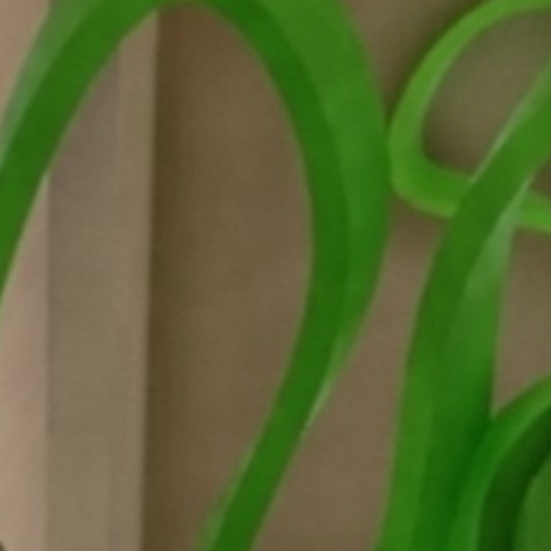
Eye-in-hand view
Q: Say the depth of point (282, 46). I need it in mm. Tell me briefly.
A: Around 65 millimeters.
Q: For this image, determine the depth of point (282, 391). I need it in mm. Tell me briefly.
A: Maybe 73 millimeters.
Q: How far does point (325, 311) lie from the point of view of this shot, in mm? Answer in a sentence.
A: It's about 71 millimeters away.
